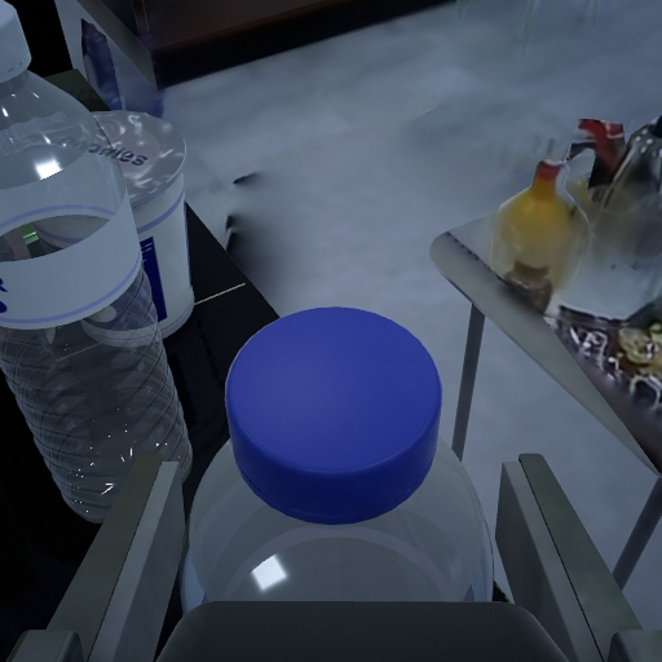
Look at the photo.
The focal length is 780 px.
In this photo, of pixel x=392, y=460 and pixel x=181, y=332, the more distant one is pixel x=181, y=332.
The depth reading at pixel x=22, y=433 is 403 mm.
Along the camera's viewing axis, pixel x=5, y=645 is 337 mm out.
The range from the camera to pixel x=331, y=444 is 101 mm.
